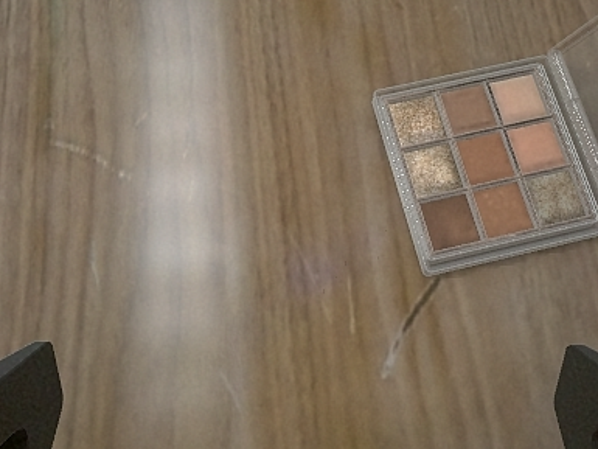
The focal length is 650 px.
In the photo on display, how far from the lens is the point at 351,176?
0.744 ft

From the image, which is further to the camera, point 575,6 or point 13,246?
point 575,6

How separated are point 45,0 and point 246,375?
0.159 metres

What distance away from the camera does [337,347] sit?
0.210m

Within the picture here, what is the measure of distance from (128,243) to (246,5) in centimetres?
10.1

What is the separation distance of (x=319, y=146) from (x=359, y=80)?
0.031 metres

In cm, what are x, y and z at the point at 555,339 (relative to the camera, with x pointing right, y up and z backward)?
(8.4, -3.7, -21.1)

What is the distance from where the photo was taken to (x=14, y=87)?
0.235m

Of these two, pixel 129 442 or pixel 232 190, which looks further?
pixel 232 190

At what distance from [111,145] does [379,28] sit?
0.108 m

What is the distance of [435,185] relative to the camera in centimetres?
21.9

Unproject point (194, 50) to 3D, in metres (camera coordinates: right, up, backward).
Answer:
(-0.039, 0.065, -0.240)

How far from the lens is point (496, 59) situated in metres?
0.240

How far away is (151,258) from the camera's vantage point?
0.716 feet

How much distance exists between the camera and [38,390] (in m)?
0.107

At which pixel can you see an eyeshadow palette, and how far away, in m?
[468, 179], 0.219 m

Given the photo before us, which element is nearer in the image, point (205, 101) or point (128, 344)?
point (128, 344)

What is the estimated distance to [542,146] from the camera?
22.3 centimetres
